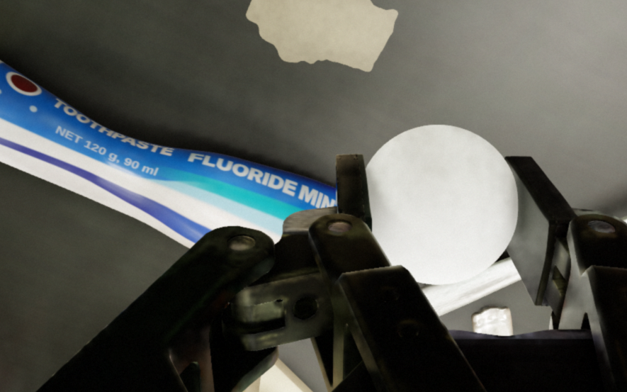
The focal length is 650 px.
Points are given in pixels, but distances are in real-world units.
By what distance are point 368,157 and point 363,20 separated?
0.052m

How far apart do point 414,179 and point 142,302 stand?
0.069 m

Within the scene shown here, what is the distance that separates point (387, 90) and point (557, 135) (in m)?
0.068

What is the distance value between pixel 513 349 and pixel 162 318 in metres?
0.053

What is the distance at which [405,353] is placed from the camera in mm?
86

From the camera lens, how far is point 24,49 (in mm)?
233

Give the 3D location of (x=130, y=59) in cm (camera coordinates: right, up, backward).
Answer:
(-6.6, 4.9, -23.5)

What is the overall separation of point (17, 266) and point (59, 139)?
8.4 centimetres

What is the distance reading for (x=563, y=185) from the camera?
256mm

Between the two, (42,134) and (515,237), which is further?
(42,134)

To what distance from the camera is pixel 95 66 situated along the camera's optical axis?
0.775 feet

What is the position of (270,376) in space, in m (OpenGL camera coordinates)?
(-0.019, -0.080, -0.288)

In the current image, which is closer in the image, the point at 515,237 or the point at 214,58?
the point at 515,237

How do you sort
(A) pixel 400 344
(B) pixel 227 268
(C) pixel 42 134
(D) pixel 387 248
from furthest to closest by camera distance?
(C) pixel 42 134
(D) pixel 387 248
(B) pixel 227 268
(A) pixel 400 344

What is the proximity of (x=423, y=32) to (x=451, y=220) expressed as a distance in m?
0.107

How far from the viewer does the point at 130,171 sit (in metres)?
0.221

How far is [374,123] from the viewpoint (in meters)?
0.245

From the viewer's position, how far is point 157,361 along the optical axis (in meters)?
0.091

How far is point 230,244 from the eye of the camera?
120 mm

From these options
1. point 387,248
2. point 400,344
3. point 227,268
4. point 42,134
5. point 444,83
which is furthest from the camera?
point 444,83

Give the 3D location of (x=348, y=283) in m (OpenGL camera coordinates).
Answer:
(0.005, -0.013, -0.101)

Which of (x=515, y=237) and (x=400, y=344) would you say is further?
(x=515, y=237)

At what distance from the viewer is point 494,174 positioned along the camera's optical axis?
0.485ft
